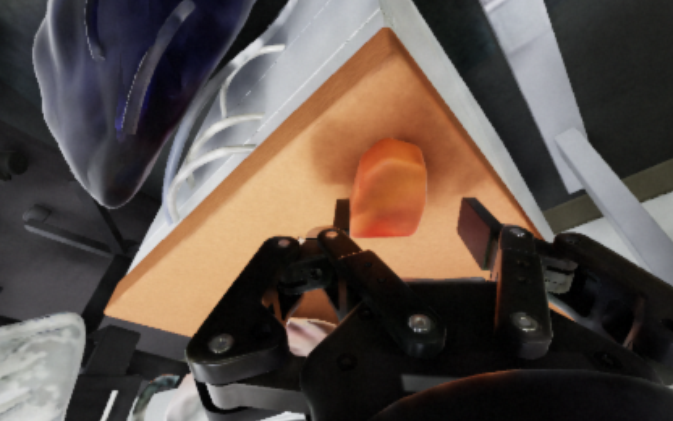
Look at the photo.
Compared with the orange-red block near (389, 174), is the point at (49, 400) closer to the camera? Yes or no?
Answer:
no
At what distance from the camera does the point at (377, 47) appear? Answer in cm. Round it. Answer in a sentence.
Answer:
The photo places the point at (377, 47) at a depth of 15 centimeters.
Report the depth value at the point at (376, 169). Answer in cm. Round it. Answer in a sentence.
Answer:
The estimated depth of the point at (376, 169) from the camera is 15 centimeters.
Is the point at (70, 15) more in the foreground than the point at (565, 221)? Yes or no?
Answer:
yes
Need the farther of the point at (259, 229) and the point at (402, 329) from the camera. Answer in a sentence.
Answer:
Between the point at (259, 229) and the point at (402, 329), the one lying at greater depth is the point at (259, 229).
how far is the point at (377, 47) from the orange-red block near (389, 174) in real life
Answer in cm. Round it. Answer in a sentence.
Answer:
From the orange-red block near (389, 174) to the point at (377, 47) it is 6 centimeters.
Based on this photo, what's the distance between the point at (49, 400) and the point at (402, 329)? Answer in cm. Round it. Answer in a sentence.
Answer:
The point at (49, 400) and the point at (402, 329) sit about 67 centimeters from each other.
